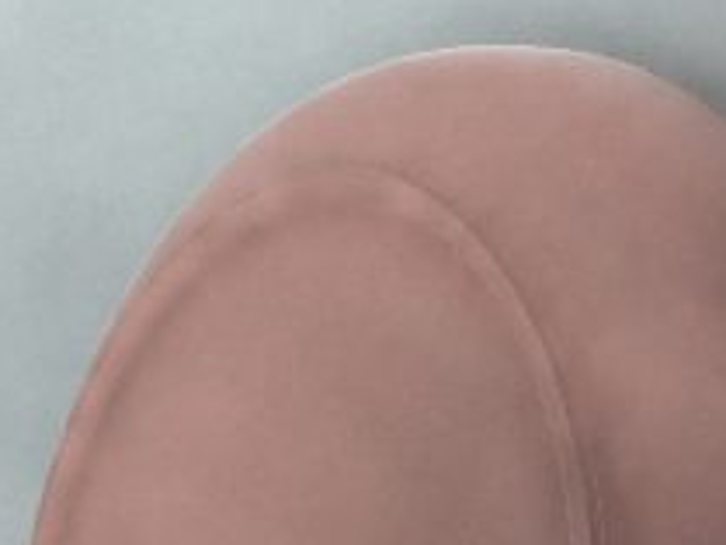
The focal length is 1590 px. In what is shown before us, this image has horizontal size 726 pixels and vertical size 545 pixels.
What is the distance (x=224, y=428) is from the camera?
248mm

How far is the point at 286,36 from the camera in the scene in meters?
0.314

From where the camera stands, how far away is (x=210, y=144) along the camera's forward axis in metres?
0.329

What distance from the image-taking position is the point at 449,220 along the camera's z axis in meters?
0.208

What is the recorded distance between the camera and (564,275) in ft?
0.634

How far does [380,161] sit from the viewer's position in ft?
0.753
